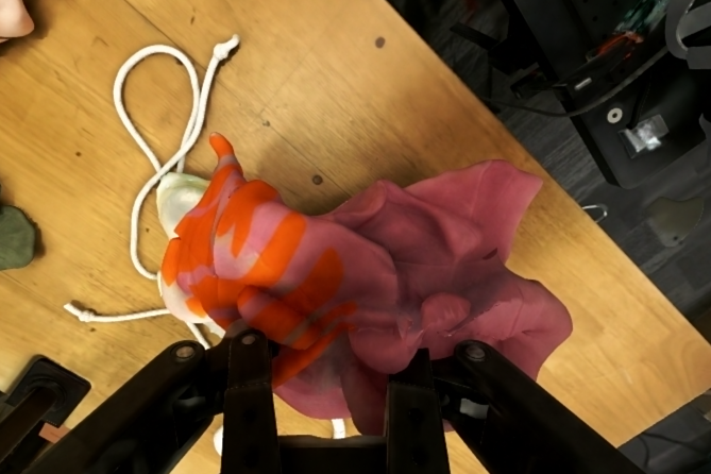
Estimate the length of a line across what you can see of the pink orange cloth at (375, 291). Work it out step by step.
Physical size ≈ 19.1 cm
Edge pixels: (160, 271), (568, 310)
Apparent size = √((568 − 160)² + (310 − 271)²) = 410 px
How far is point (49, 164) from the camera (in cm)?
29.3
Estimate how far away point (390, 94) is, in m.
0.276
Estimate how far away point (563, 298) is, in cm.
33.4
